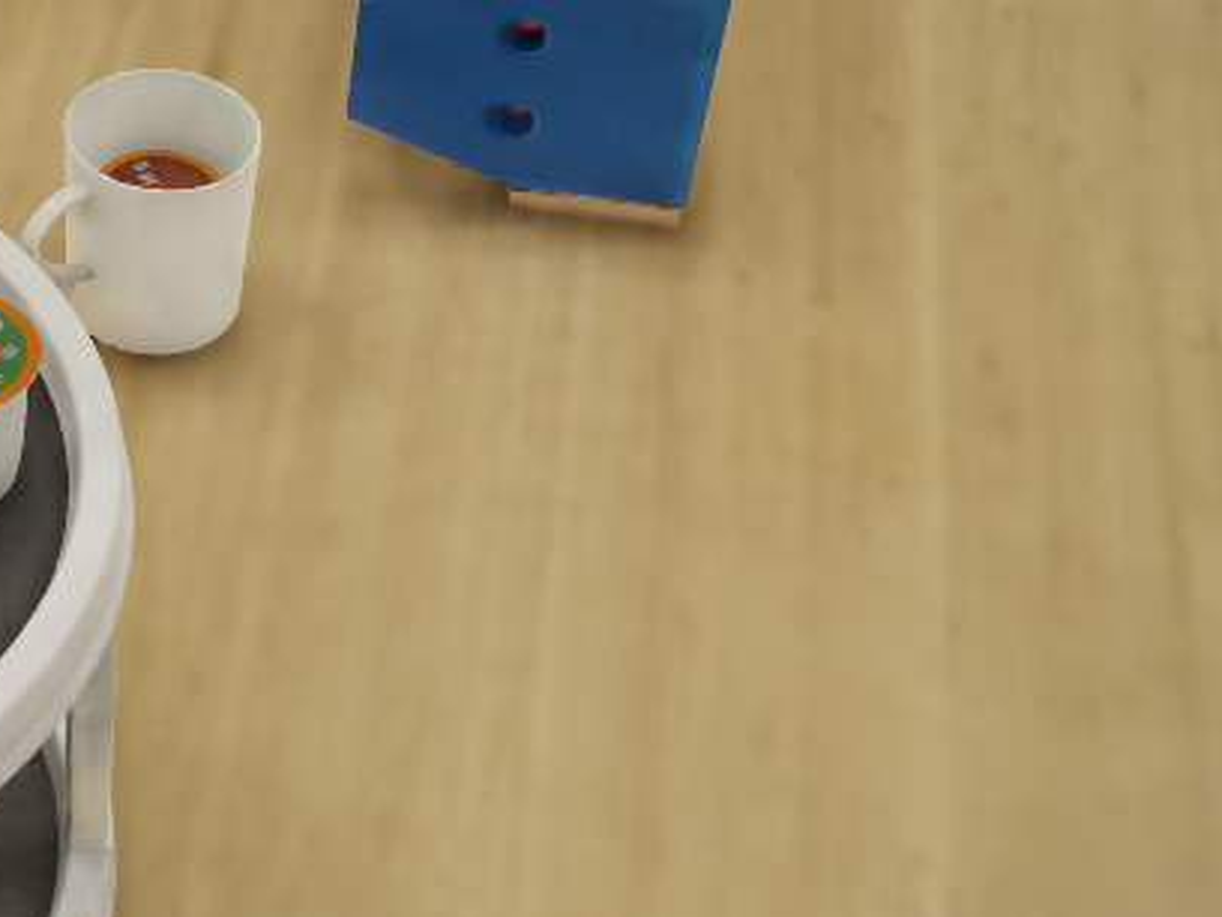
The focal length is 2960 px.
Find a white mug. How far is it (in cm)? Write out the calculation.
Position in the image: (184, 301)
Opposite edges: (119, 347), (159, 68)
Span in the image = √((159 − 119)² + (347 − 68)²) = 282 px
True span ≈ 10.4 cm
Depth = focal length × true span ÷ span in the image = 2960 × 10.4 ÷ 282 = 109.2 cm
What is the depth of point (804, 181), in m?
1.219
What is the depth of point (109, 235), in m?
1.073
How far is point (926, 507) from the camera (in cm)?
109.7
